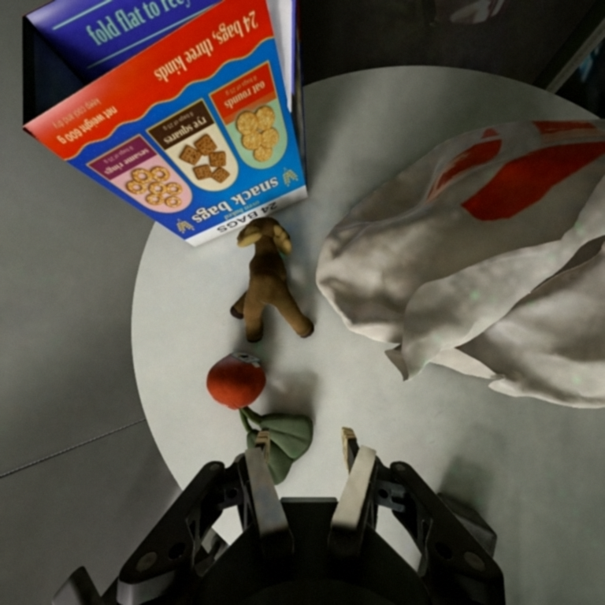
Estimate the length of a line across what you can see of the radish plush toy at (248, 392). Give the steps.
True size ~ 16.9 cm
Edges: (223, 356), (297, 459)
Size in pixels = sqrt((297 - 223)**2 + (459 - 356)**2) = 127 px
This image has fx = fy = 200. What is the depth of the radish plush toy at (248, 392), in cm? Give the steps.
Distance = focal length * true size / size in pixels = 200 * 16.9 / 127 = 26.6 cm
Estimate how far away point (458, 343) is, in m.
0.20
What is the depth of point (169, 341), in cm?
35.5
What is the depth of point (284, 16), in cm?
17.4
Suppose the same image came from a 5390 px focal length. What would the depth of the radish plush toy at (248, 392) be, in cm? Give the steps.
Distance = focal length * true size / size in pixels = 5390 * 16.9 / 127 = 717.3 cm
